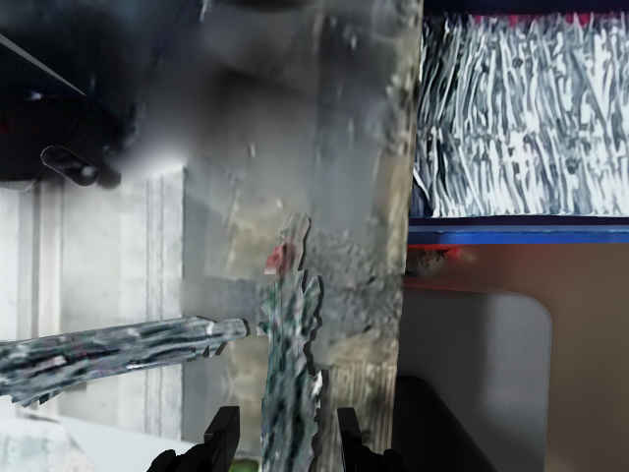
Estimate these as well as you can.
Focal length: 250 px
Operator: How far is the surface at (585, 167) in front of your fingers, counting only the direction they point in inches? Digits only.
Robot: 5.5
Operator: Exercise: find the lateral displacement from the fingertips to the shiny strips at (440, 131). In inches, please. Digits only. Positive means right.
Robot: 5.6
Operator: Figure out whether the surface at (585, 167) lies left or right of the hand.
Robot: right
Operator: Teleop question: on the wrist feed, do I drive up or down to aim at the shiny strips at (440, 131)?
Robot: up
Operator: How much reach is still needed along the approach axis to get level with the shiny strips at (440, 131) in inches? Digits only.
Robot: 5.2
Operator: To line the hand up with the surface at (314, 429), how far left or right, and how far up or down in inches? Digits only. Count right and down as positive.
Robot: (0.5, 0.6)
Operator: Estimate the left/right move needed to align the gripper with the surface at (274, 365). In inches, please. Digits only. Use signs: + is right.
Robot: -0.3
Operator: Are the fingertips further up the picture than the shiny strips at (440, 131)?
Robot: no
